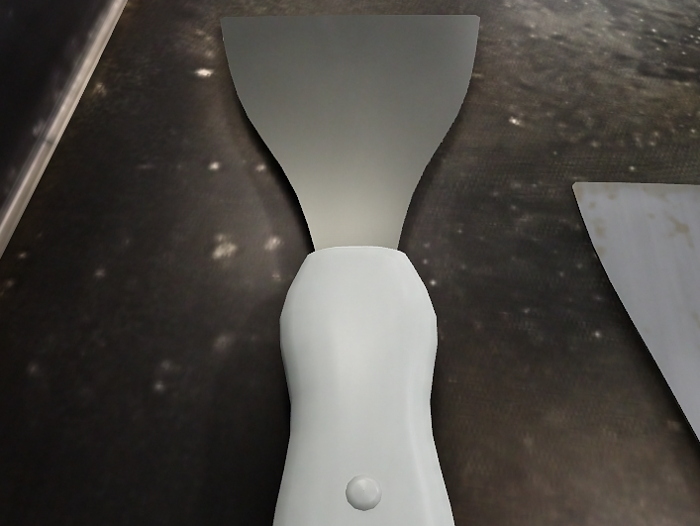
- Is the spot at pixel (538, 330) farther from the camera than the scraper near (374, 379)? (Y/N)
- Y
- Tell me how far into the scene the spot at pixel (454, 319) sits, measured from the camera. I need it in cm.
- Estimated at 19.9 cm.
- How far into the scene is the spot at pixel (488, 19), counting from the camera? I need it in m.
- Estimated at 0.280 m.
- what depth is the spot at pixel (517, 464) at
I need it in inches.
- Looks like 6.9 in.
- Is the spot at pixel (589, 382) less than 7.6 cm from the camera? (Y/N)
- N
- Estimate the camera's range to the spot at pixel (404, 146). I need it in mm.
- Close to 231 mm.
